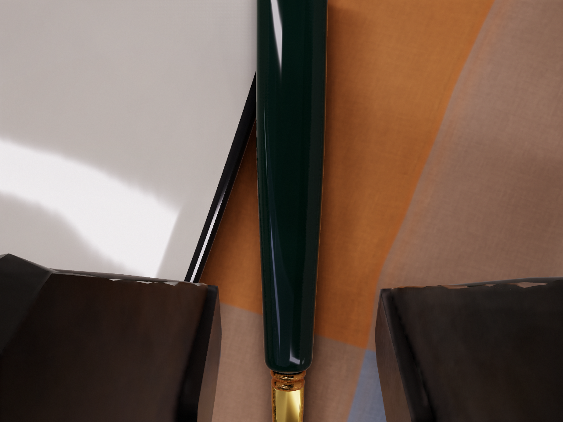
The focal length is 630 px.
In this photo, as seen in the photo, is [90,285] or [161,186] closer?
[90,285]

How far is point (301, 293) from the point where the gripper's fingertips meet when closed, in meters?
0.036

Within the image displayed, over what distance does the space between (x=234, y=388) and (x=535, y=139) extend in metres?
0.094

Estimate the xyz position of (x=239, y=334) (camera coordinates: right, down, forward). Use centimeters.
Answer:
(-1.0, 3.0, 15.1)

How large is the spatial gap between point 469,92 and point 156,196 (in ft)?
0.252

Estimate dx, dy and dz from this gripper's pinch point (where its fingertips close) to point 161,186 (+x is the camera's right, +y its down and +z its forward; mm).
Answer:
(-29, -15, 41)

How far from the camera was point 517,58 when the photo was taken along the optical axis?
0.486 feet

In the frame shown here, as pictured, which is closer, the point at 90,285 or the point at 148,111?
the point at 90,285

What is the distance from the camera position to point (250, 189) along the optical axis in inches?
5.87

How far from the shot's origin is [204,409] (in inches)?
3.28

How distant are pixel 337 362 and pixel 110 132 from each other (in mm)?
75

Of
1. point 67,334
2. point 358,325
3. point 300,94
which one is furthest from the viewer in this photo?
point 358,325

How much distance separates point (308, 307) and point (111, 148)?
55mm

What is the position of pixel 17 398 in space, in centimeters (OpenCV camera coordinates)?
(-1.3, 0.9, 3.2)

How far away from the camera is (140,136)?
13.8 centimetres

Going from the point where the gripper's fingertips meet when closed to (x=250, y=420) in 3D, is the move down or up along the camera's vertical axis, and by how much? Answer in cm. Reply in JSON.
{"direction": "down", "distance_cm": 4.1}

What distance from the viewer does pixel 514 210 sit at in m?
0.150

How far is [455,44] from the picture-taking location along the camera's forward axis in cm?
14.8

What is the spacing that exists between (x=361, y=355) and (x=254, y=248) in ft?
0.117

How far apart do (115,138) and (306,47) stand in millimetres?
47

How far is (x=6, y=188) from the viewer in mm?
140

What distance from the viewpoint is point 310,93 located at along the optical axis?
12.5 cm

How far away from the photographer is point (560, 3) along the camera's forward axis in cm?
14.8

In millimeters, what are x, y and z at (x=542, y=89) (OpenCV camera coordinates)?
(62, -29, 149)

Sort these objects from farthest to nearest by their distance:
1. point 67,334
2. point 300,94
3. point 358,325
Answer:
1. point 358,325
2. point 300,94
3. point 67,334

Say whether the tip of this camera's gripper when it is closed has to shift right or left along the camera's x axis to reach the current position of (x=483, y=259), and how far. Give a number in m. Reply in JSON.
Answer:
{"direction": "right", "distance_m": 0.046}

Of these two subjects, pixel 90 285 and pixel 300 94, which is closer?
pixel 90 285
